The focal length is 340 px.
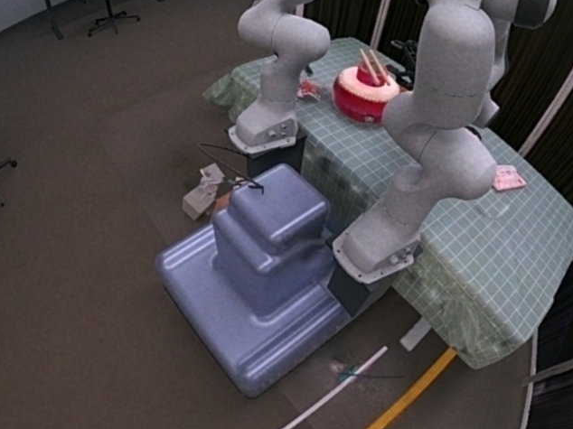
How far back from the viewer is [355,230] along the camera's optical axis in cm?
78.5

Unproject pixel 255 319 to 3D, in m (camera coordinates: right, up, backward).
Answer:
(-0.100, -0.338, -1.070)

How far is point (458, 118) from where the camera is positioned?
44.6cm

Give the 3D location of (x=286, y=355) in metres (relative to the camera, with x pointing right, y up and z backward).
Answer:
(0.004, -0.435, -1.000)

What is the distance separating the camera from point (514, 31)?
1214mm

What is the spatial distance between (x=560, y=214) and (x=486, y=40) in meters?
1.058

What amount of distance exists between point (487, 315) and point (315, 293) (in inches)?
22.50

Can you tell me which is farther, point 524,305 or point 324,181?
point 324,181

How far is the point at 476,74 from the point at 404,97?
0.703ft

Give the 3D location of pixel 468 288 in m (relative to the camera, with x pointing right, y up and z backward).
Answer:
(0.486, -0.188, -0.811)

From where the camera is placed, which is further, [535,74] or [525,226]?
[535,74]

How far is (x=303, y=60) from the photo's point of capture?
2.657 feet

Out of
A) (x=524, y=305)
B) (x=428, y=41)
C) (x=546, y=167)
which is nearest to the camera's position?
(x=428, y=41)

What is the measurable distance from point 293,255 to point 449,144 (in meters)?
0.495

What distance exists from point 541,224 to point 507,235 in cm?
20.3

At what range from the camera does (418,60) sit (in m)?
0.416

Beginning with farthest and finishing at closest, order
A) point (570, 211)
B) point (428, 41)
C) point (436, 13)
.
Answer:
point (570, 211), point (428, 41), point (436, 13)

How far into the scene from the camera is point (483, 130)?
4.034ft

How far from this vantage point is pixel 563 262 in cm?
87.9

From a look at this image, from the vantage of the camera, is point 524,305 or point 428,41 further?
point 524,305

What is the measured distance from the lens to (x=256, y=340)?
1.031 metres

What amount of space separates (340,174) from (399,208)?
1.259ft

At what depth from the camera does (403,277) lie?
0.981 m
